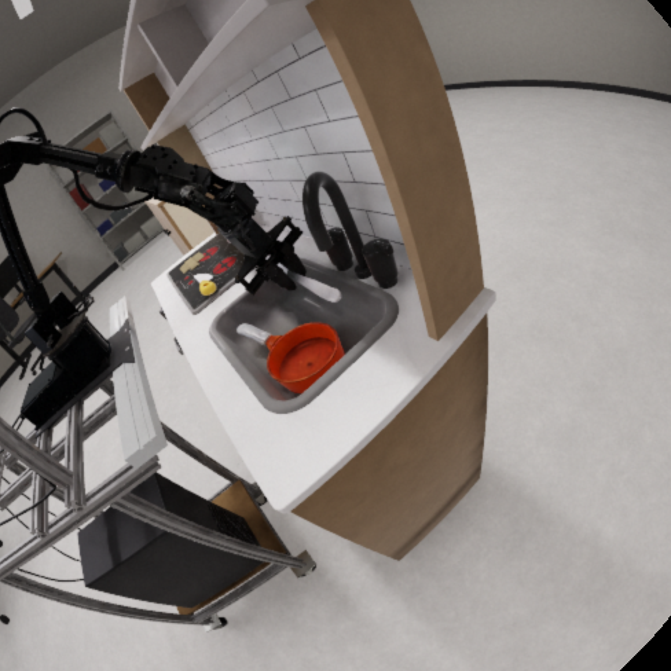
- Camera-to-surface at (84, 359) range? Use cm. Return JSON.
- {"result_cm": 38.3}
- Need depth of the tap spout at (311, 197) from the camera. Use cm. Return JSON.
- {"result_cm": 26.8}
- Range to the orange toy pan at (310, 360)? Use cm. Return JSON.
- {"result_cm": 39.3}
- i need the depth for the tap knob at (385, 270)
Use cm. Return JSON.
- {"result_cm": 34.1}
